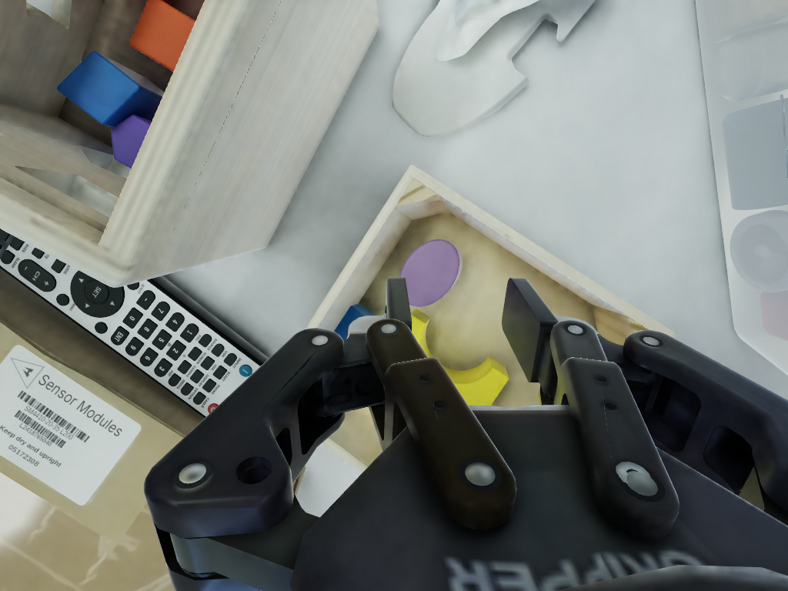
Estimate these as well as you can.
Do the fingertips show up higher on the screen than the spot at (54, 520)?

yes

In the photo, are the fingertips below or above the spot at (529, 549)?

above

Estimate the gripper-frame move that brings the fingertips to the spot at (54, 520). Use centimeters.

left by 19.7 cm, down by 12.9 cm, forward by 1.0 cm

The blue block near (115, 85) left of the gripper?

yes

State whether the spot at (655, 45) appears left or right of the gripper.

right

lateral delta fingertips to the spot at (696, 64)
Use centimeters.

right by 14.6 cm

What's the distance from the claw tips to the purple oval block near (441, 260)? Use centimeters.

3.5 cm

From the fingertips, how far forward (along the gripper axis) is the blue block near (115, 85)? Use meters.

0.074 m

